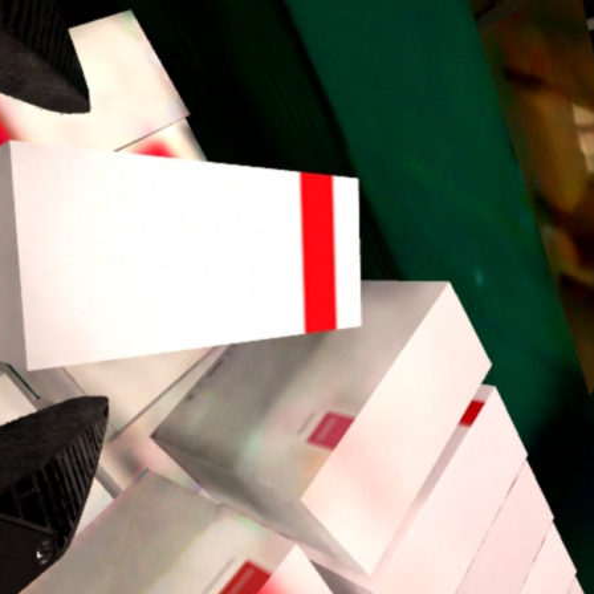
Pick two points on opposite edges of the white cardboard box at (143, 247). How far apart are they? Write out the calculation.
Actual span ≈ 6.1 cm
Edges: (134, 153), (153, 353)
Span in pixels = √((153 - 134)² + (353 - 153)²) = 201 px
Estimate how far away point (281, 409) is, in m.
0.29
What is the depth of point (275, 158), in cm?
71.7
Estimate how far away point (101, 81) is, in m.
0.30
